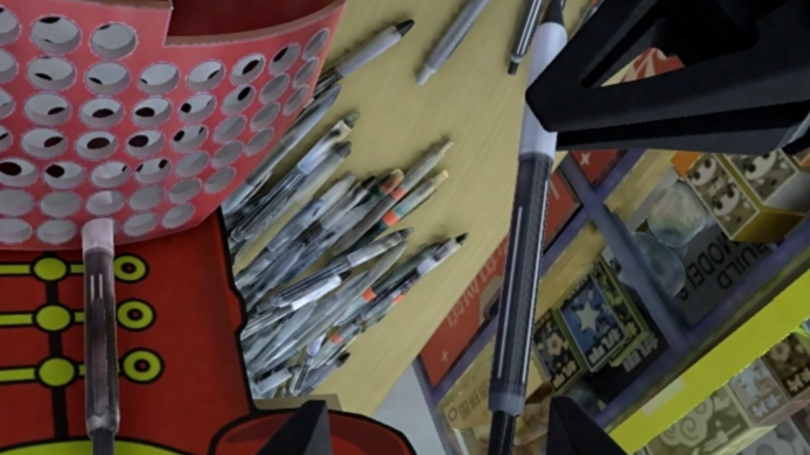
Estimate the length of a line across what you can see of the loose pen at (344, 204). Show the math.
True size ~ 8.0 cm
Edges: (303, 242), (376, 176)
Apparent size = sqrt((376 - 303)**2 + (242 - 176)**2) = 98 px
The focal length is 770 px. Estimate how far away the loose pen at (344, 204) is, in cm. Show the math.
Distance = focal length * true size / apparent size = 770 * 8.0 / 98 = 62.9 cm
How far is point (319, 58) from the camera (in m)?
0.33
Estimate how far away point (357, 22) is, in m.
0.48
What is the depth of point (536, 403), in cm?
174.1
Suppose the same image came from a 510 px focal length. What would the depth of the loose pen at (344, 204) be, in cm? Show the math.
Distance = focal length * true size / apparent size = 510 * 8.0 / 98 = 41.6 cm
